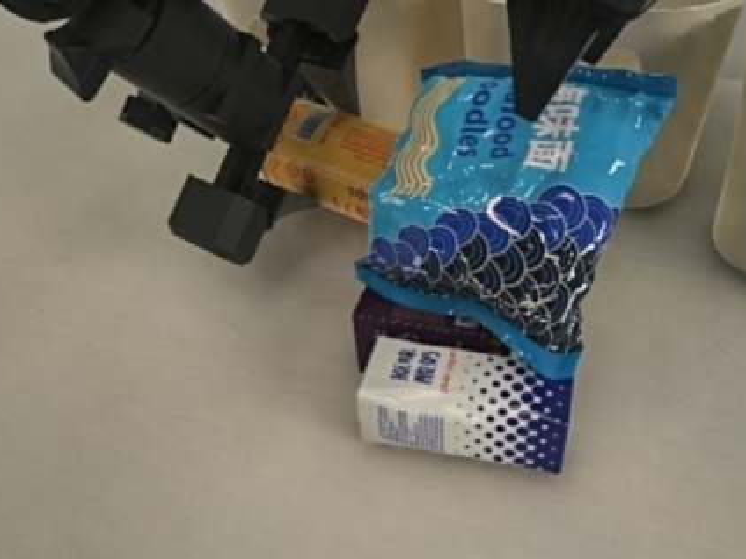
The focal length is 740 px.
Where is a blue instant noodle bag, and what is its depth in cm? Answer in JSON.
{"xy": [535, 196], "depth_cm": 37.5}
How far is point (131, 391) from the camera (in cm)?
45.4
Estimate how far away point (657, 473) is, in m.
0.372
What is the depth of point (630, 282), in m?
0.479
